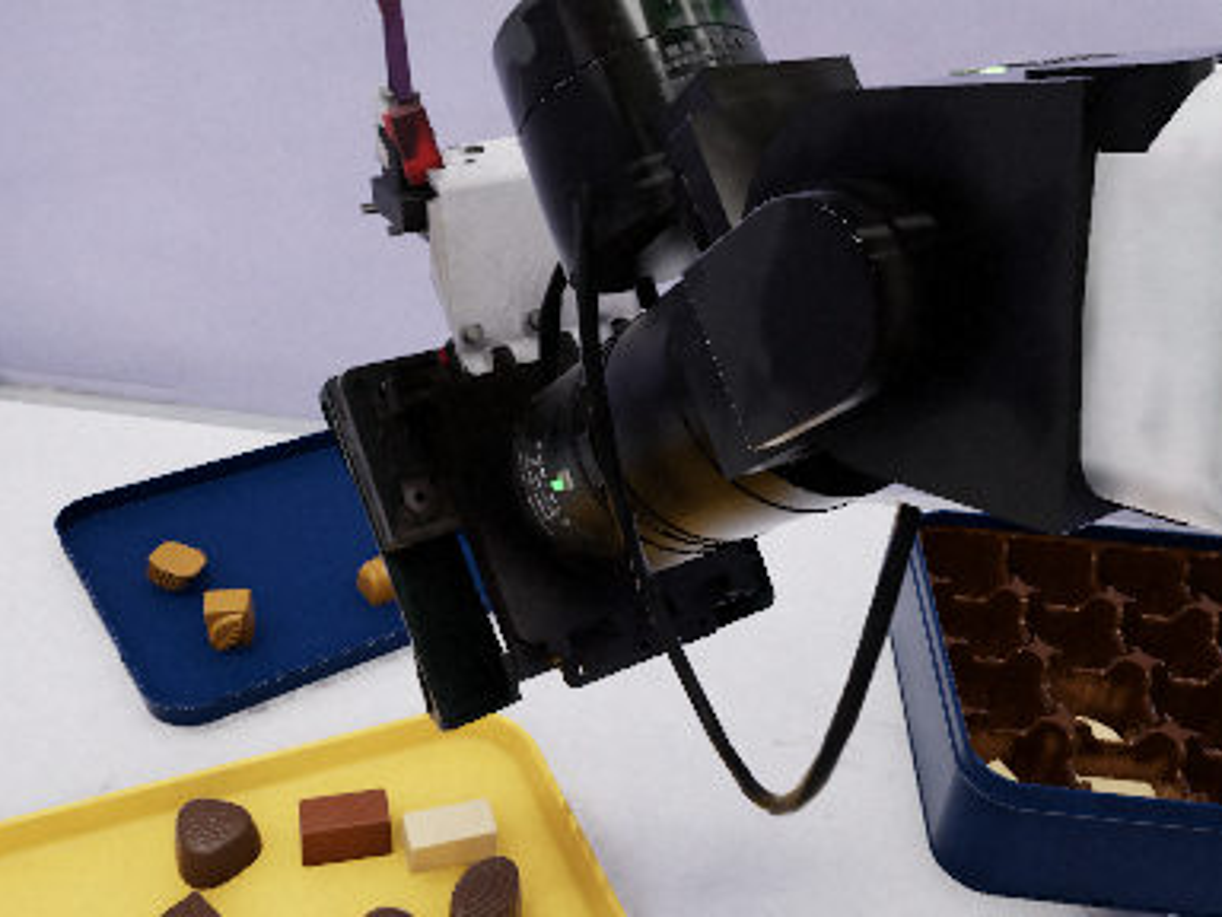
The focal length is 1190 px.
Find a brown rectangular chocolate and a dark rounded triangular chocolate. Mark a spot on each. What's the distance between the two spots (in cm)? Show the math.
Brown rectangular chocolate: at (323, 832), depth ≈ 45.6 cm
Dark rounded triangular chocolate: at (211, 838), depth ≈ 44.9 cm
Difference in the image plane ≈ 4.1 cm
Depth difference = 45.6 - 44.9 = 0.7 cm
Total distance = sqrt(difference in the image plane^2 + depth difference^2) = sqrt(4.1^2 + 0.7^2) = 4.2 cm
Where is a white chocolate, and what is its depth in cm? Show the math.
Position in the image: (459, 829)
Opposite edges: (404, 845), (496, 826)
Size in pixels = sqrt((496 - 404)^2 + (845 - 826)^2) = 94 px
Real size ≈ 3.5 cm
Distance = focal length * real size / size in pixels = 1190 * 3.5 / 94 = 44.3 cm
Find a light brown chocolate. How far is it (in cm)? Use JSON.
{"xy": [170, 568], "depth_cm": 59.2}
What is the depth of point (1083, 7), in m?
0.589
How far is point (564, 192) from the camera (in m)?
0.243
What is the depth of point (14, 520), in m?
0.647
